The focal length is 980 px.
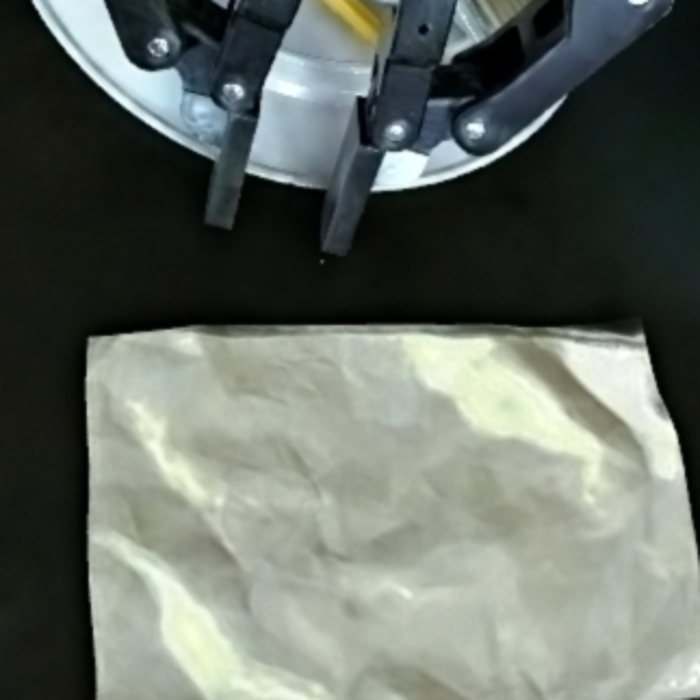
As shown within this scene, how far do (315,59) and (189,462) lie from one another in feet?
0.390

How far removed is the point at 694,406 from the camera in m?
0.294

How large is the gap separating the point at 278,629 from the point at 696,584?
119 mm

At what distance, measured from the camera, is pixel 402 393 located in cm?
26.8

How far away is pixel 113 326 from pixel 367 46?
0.109 metres

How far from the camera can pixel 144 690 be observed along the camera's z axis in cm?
23.1

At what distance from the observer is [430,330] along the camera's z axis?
0.892 feet

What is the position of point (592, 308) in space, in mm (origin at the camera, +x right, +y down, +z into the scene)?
(73, -12, 295)

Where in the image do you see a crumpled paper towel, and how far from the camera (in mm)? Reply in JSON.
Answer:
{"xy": [562, 579], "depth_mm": 263}

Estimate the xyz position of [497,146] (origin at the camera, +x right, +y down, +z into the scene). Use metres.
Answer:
(0.036, -0.049, 0.240)

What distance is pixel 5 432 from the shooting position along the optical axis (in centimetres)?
24.4

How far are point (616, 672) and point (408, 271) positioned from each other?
4.89 inches

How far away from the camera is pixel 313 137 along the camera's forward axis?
0.282 metres

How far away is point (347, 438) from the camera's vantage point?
10.27 inches

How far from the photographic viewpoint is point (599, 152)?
0.313 metres
